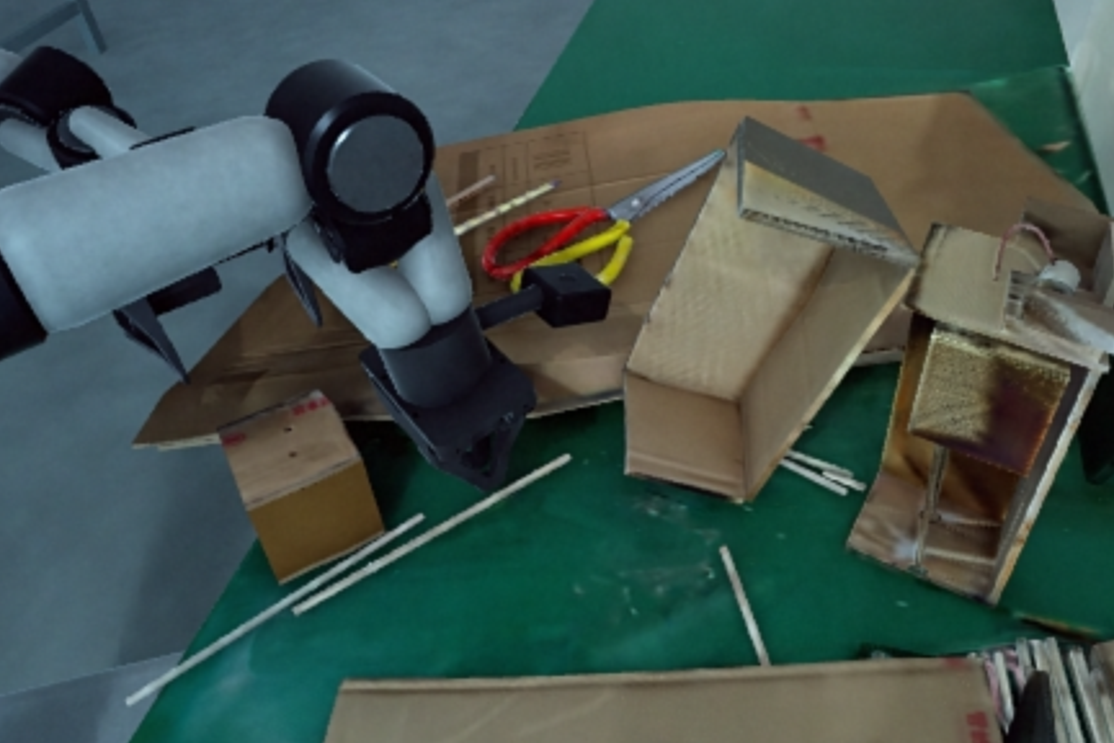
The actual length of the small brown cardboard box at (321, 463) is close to 10.6cm.
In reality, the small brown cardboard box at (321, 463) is 7.1cm wide.
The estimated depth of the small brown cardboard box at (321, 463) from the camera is 58.0cm.
